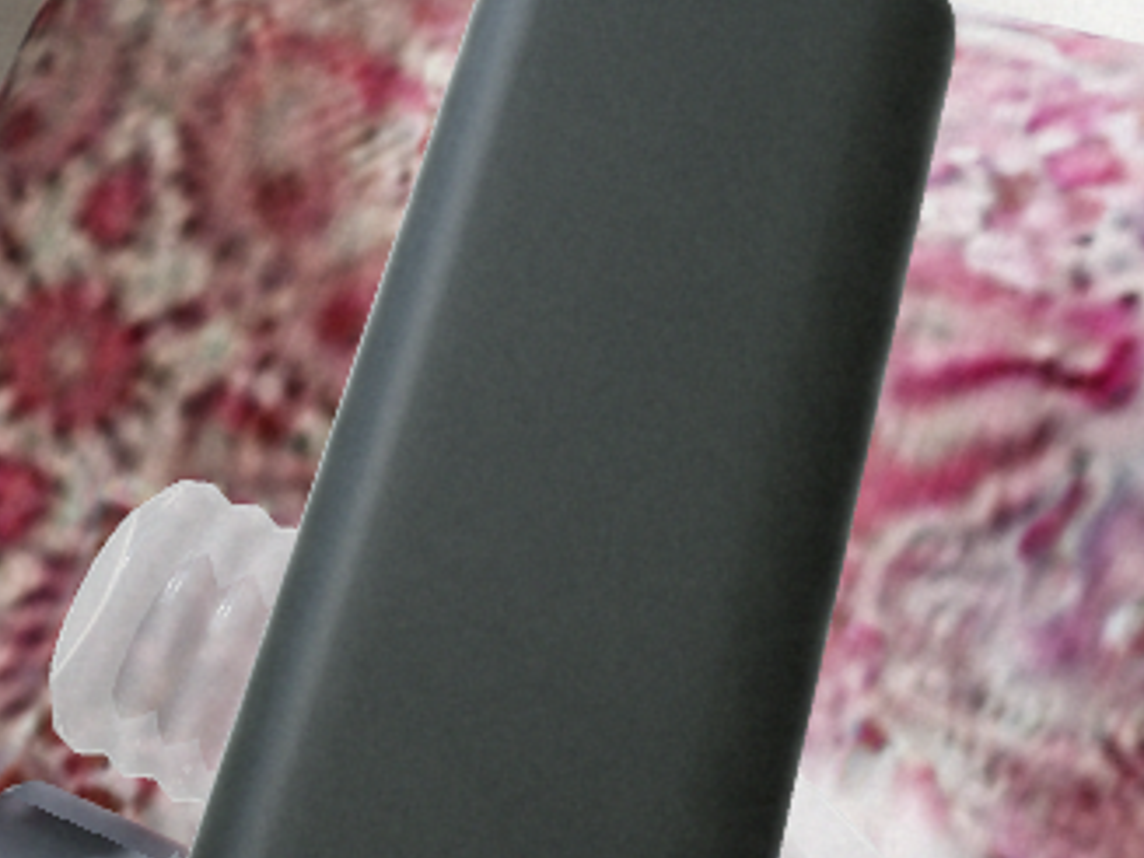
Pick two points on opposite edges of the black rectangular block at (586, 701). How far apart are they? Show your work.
Real size: about 3.9 cm
Edges: (263, 630), (803, 749)
Size in the image = sqrt((803 - 263)^2 + (749 - 630)^2) = 553 px
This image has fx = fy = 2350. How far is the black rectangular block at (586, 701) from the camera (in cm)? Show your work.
Depth = focal length * real size / size in the image = 2350 * 3.9 / 553 = 16.6 cm
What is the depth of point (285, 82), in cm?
53.3
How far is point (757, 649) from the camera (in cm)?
16.3
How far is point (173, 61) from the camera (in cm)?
54.1
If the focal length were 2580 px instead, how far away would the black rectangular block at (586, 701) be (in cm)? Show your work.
Depth = focal length * real size / size in the image = 2580 * 3.9 / 553 = 18.2 cm
